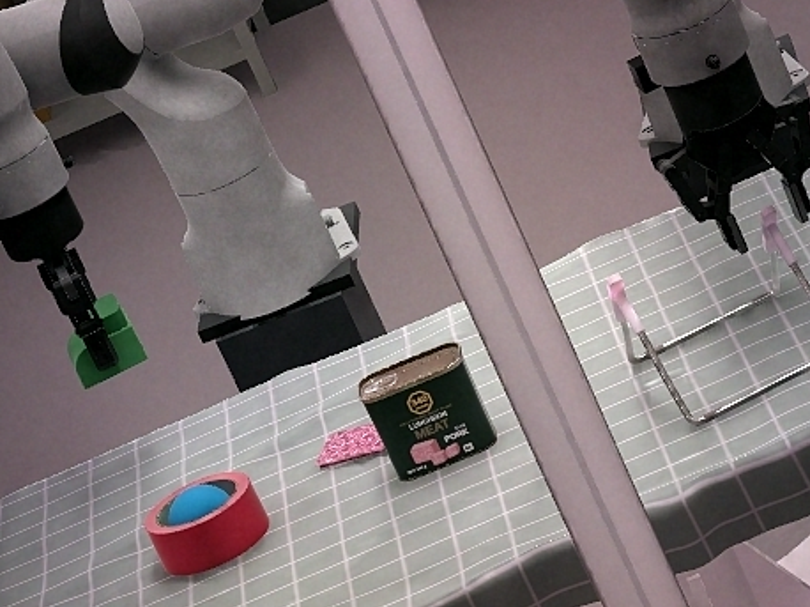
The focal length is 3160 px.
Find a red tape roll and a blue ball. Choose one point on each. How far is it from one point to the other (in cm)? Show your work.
Red tape roll: at (243, 508), depth ≈ 275.8 cm
Blue ball: at (207, 498), depth ≈ 276.0 cm
Offset in the image plane ≈ 3.2 cm
Depth offset = 276.0 - 275.8 = 0.2 cm
Straight-line distance = √(offset in the image plane² + depth offset²) = √(3.2² + 0.2²) = 3.2 cm
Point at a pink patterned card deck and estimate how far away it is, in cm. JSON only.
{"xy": [356, 436], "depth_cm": 287.5}
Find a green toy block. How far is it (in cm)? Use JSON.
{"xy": [114, 319], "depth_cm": 288.6}
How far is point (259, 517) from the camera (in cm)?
277.6
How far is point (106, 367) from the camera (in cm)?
288.9
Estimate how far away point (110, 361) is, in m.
2.883
